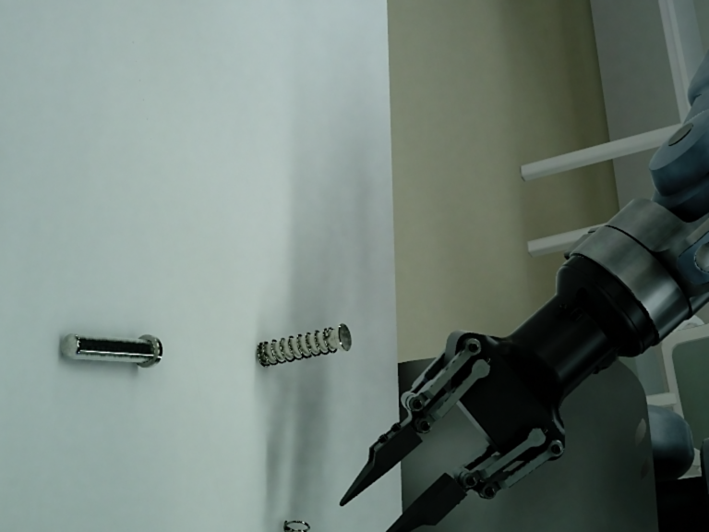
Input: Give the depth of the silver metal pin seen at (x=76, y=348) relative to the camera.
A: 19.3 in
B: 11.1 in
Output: A
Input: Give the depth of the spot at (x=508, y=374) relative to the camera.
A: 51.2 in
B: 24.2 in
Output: B
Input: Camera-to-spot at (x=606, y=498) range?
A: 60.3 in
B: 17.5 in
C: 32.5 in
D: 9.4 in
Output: C
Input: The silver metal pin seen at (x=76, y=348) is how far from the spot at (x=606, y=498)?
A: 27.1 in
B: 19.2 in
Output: B
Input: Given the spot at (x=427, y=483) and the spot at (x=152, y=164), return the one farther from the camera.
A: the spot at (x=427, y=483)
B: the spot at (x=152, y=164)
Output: A
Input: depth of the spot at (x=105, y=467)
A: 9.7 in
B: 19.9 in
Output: B
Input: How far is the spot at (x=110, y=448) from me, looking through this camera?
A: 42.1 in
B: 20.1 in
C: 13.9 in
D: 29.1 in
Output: B
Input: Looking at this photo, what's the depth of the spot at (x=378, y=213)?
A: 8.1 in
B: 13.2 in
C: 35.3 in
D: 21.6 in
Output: C
